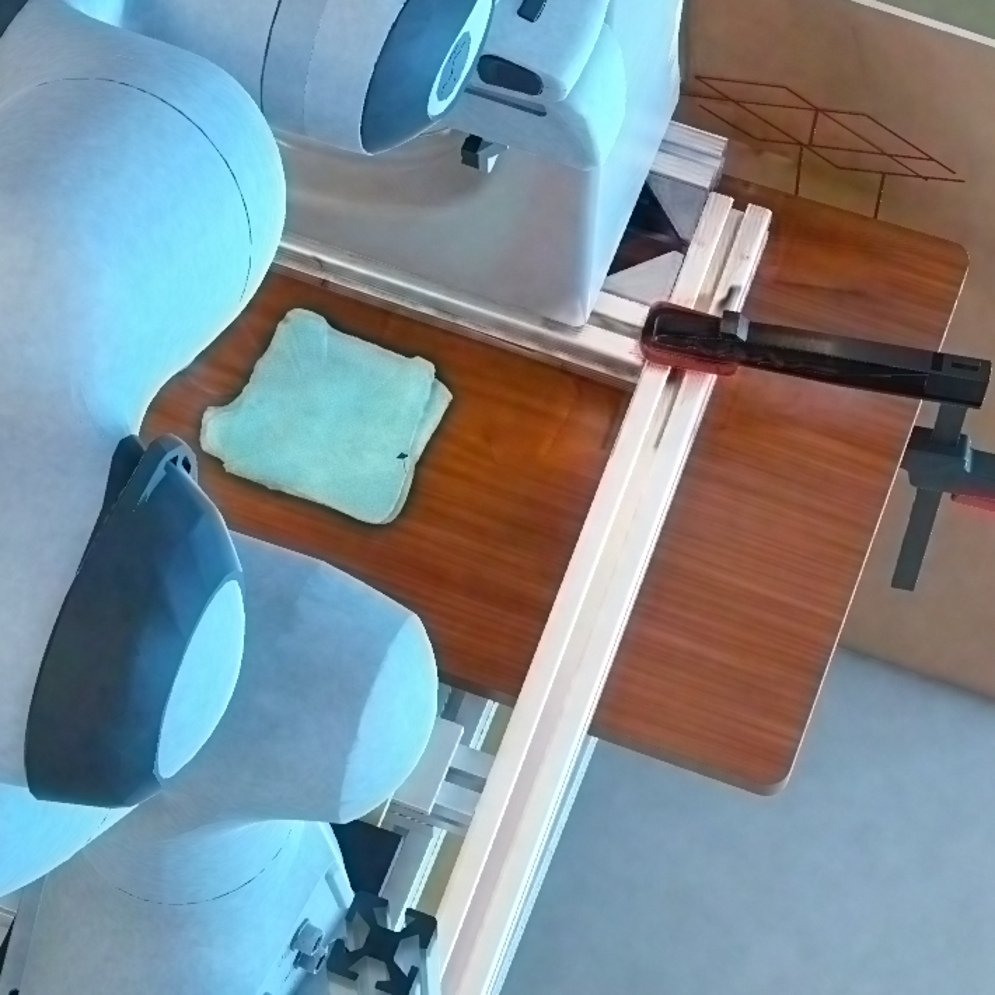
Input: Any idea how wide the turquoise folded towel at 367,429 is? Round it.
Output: 0.1 m
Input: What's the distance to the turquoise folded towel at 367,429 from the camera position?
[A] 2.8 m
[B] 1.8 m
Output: [B] 1.8 m
